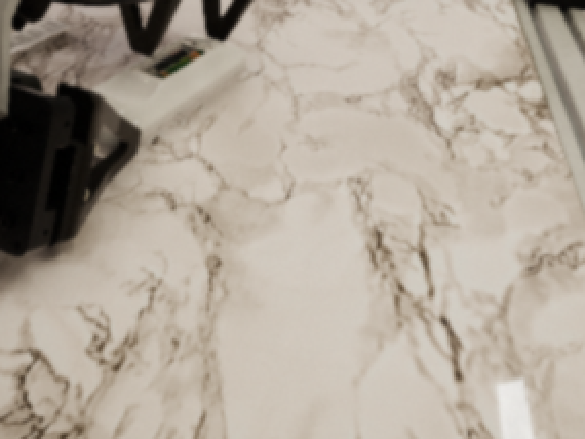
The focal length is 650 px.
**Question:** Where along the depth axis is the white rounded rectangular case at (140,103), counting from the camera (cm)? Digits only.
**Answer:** 35.3

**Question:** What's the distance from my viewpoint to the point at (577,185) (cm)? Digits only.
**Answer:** 36.9

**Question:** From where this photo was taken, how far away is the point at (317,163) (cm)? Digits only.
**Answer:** 35.9

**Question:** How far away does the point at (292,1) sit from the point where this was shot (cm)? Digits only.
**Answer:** 53.6

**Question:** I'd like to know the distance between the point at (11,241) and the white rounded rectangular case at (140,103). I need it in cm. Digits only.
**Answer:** 12.1

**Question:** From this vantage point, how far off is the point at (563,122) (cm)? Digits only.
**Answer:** 42.1

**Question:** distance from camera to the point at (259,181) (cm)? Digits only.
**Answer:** 34.3

